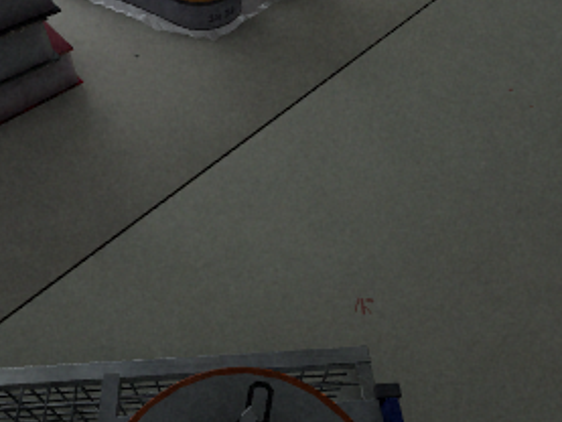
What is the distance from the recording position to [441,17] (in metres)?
0.482

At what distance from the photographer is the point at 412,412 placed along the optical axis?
279mm

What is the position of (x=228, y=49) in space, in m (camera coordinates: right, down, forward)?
(-0.047, -0.140, 0.441)

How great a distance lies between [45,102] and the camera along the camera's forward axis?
0.394 meters

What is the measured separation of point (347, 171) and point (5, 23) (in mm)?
255

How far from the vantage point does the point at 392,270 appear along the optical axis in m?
0.326

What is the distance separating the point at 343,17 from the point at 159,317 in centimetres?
32.3

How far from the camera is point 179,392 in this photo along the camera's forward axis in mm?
96

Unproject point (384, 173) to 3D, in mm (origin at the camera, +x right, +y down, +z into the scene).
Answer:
(70, -27, 370)

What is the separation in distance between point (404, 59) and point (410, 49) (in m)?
0.016

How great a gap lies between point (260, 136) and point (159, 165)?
0.077m

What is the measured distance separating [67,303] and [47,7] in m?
0.205

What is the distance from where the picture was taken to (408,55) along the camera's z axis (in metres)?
0.447

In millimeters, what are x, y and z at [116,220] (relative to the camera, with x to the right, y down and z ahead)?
(-108, 5, 335)

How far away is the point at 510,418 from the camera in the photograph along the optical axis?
281mm

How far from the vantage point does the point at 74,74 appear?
40.0cm

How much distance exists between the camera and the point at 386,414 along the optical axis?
0.579ft

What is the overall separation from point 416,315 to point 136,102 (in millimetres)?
255
